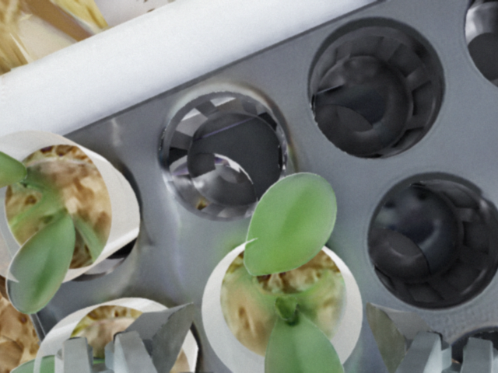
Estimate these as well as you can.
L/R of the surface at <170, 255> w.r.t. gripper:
left
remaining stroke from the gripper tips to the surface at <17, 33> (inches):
1.8
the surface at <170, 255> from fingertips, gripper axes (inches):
left 2.4, up 0.8, forward 1.0
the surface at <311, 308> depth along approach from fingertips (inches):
0.6
